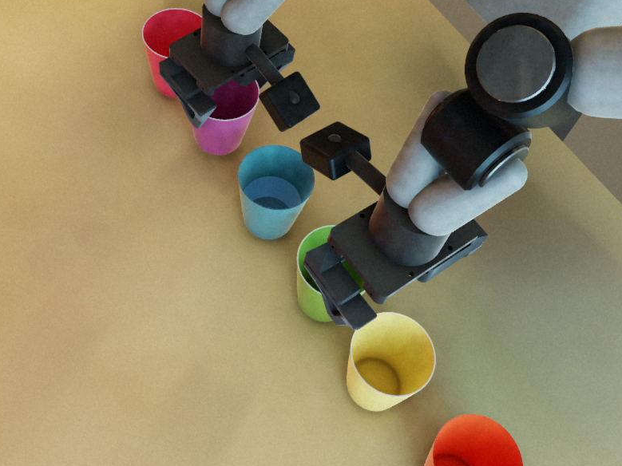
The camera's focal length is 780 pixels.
Could you tell me the width of the plastic cup located at 261,190?
Approximately 3.0 inches.
Let me check the distance from the yellow plastic cup located at 382,345 to the plastic cup located at 261,190.
About 8.0 inches.
How far from the camera would you say the plastic cup located at 261,190 is?
That's 32.9 inches.
